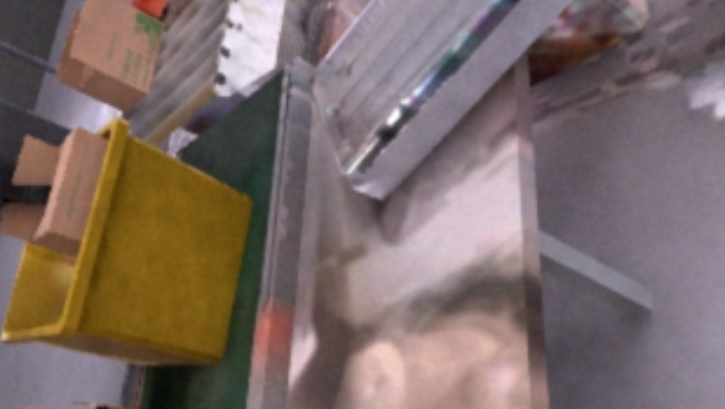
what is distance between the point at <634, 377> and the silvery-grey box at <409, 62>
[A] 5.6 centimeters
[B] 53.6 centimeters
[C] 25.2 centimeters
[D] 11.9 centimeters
[B] 53.6 centimeters
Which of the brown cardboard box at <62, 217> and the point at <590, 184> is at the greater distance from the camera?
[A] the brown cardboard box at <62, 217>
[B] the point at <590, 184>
[B] the point at <590, 184>
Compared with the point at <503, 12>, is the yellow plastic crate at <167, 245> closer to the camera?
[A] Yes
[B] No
[B] No
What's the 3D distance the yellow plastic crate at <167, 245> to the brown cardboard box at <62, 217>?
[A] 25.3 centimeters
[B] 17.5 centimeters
[B] 17.5 centimeters
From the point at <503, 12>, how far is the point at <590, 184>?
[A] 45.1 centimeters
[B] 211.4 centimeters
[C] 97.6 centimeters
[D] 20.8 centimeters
[A] 45.1 centimeters
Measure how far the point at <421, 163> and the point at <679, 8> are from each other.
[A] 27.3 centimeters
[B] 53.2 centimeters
[B] 53.2 centimeters
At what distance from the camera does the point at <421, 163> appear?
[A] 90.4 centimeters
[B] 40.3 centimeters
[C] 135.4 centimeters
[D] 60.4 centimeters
[A] 90.4 centimeters
